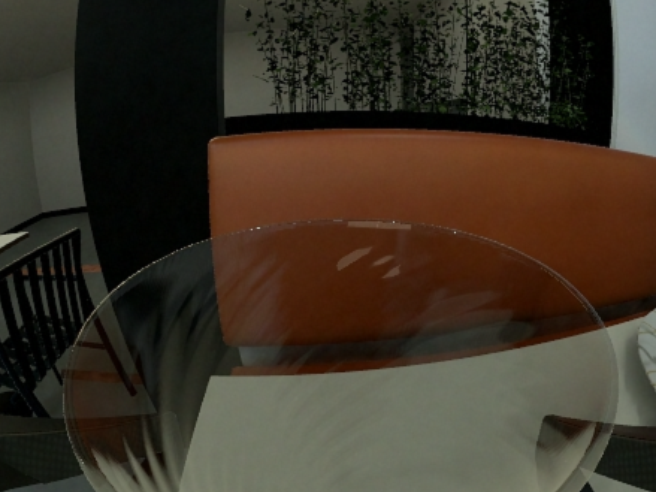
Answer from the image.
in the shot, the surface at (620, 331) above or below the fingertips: Above
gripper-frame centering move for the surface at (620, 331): Right by 257 millimetres and down by 44 millimetres
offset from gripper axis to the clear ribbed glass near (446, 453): Right by 28 millimetres and down by 15 millimetres
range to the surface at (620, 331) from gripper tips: 325 millimetres
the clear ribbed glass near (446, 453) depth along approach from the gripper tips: 19 millimetres
